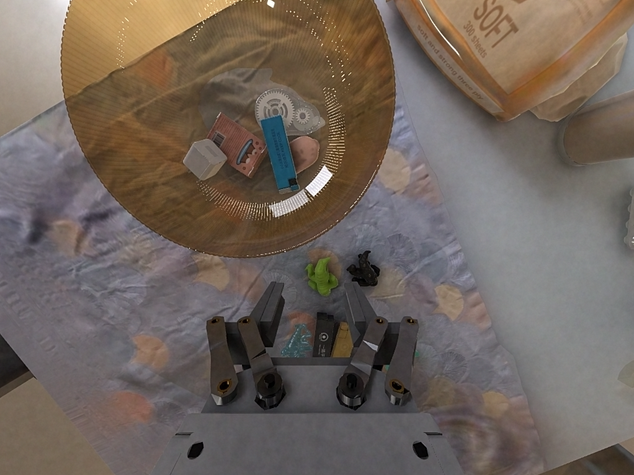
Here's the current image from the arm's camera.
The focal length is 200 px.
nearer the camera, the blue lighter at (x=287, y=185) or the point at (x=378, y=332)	The point at (x=378, y=332)
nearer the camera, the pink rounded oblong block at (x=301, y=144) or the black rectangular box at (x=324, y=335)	The pink rounded oblong block
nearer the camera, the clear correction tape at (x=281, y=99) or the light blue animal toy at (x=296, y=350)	The clear correction tape
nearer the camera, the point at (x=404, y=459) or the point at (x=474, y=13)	The point at (x=404, y=459)
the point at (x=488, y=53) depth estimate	8.3 in
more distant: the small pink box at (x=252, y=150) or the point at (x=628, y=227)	The point at (x=628, y=227)
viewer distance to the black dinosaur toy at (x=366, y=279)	10.0 in
